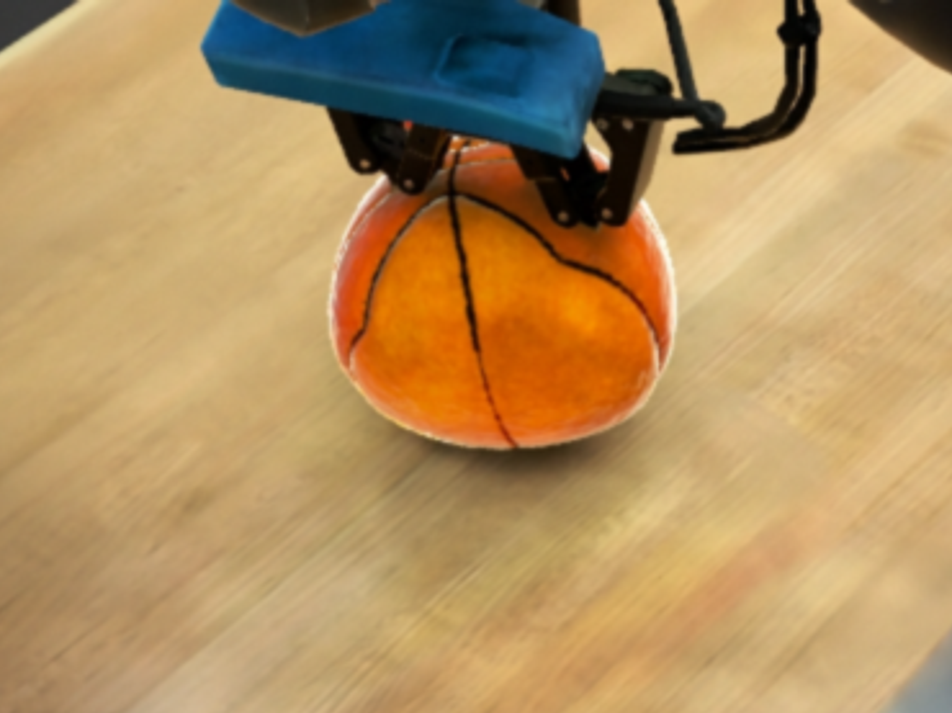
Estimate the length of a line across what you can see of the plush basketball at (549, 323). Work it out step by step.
Physical size ≈ 13.5 cm
Endpoints: (340, 244), (665, 367)
Size in pixels = √((665 − 340)² + (367 − 244)²) = 347 px
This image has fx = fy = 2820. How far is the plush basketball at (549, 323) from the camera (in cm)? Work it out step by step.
Distance = focal length × physical size ÷ size in pixels = 2820 × 13.5 ÷ 347 = 109.7 cm
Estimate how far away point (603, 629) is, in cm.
108.6
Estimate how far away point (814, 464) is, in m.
1.14
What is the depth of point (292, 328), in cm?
121.7
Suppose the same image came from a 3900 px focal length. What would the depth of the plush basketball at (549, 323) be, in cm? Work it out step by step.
Distance = focal length × physical size ÷ size in pixels = 3900 × 13.5 ÷ 347 = 151.7 cm
